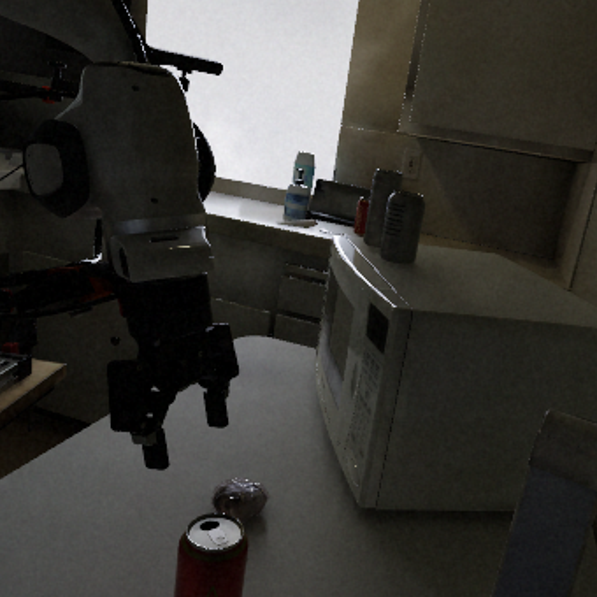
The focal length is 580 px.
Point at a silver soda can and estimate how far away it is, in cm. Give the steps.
Location: (413, 209)
Endpoints: (396, 263), (409, 191)
Size in the image = sqrt((409 - 396)^2 + (263 - 191)^2) = 73 px
Real size: about 12.4 cm
Distance = focal length * real size / size in the image = 580 * 12.4 / 73 = 98.5 cm
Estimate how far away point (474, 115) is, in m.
1.803
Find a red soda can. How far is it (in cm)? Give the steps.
Location: (220, 553)
Endpoints: (176, 580), (243, 587)
Size in the image = sqrt((243 - 176)^2 + (587 - 580)^2) = 67 px
Real size: about 6.4 cm
Distance = focal length * real size / size in the image = 580 * 6.4 / 67 = 55.4 cm
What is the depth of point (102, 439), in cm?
89.8
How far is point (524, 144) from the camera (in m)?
1.794
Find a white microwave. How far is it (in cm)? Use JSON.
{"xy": [432, 388], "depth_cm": 77.4}
